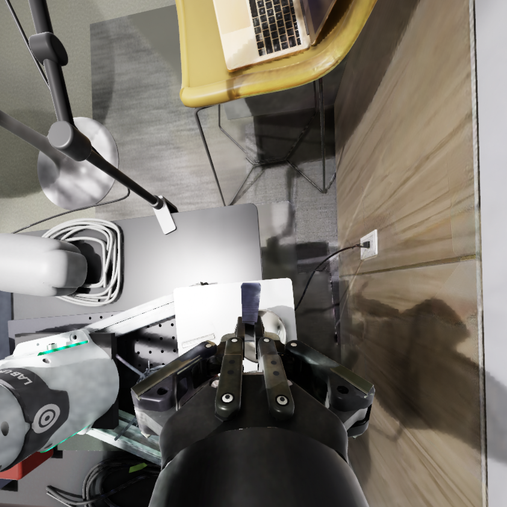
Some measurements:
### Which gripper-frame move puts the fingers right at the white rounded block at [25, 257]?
To get to the white rounded block at [25, 257]: 37.8 centimetres left, 2.1 centimetres up and 19.8 centimetres forward.

